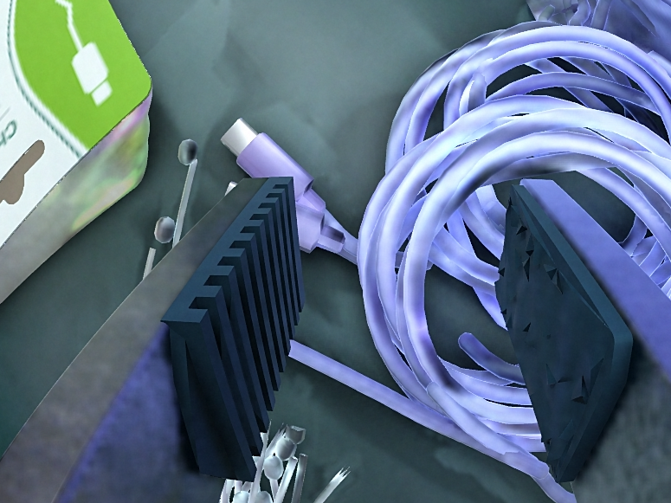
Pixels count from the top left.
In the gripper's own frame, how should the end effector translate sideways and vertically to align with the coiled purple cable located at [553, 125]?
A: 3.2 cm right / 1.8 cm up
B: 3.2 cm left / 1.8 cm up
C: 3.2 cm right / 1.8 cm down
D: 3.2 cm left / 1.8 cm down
A

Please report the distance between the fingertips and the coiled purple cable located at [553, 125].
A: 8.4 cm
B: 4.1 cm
B

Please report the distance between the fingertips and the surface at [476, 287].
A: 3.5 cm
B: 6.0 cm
A

